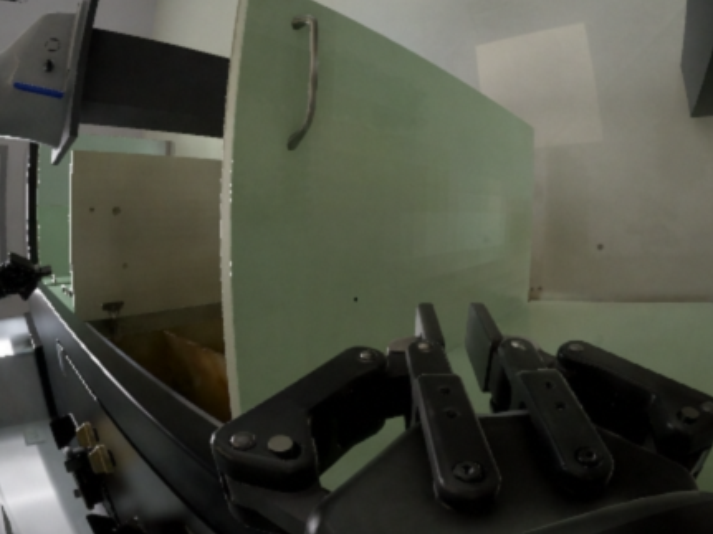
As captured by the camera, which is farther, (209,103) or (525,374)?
(209,103)

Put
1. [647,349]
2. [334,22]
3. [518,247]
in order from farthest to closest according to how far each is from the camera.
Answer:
[518,247] → [647,349] → [334,22]

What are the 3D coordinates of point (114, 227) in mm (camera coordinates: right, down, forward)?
(-553, -79, 817)

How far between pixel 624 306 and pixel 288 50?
0.693 metres

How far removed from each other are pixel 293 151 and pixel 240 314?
0.128 meters

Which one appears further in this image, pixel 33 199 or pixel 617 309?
pixel 33 199

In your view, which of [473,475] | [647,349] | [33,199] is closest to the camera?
[473,475]

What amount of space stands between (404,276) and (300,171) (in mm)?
178

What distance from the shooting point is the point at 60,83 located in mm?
396

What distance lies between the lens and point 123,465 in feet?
1.391

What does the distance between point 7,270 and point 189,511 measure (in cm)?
73.6

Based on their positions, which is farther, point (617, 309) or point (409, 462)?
point (617, 309)

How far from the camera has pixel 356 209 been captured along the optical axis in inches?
14.20

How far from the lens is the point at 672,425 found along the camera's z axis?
0.073m

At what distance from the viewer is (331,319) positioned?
13.88 inches

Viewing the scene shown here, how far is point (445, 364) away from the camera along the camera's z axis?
111 millimetres

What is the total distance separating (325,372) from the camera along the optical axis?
0.356ft

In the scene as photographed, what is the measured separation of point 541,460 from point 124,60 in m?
0.642

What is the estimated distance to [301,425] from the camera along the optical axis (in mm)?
87

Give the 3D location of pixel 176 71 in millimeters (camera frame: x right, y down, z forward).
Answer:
(-286, -294, 538)

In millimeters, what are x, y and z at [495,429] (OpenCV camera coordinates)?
(32, 38, 86)

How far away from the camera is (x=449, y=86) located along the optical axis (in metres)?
0.464

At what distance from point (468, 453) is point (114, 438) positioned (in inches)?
20.26
